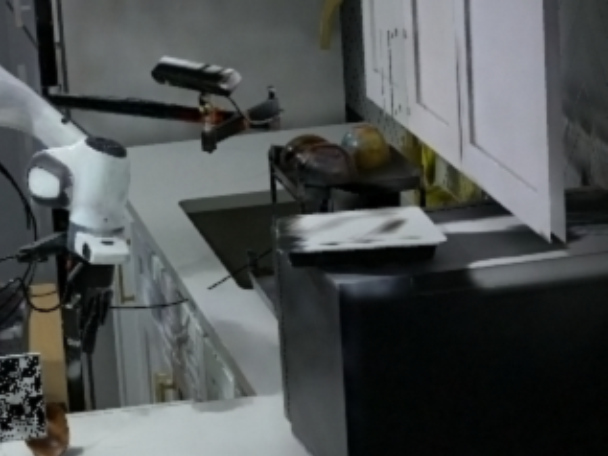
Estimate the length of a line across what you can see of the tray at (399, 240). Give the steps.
True span ≈ 23.4 cm
Edges: (276, 242), (440, 231)
Span in the image = √((440 - 276)² + (242 - 231)²) = 164 px
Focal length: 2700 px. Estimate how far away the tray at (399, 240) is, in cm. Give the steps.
Depth = focal length · true span / span in the image = 2700 · 23.4 / 164 = 385.2 cm
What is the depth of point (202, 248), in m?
5.31
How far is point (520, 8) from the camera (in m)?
3.75
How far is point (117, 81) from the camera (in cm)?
624.4
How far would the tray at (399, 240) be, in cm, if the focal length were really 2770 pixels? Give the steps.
Depth = focal length · true span / span in the image = 2770 · 23.4 / 164 = 395.2 cm
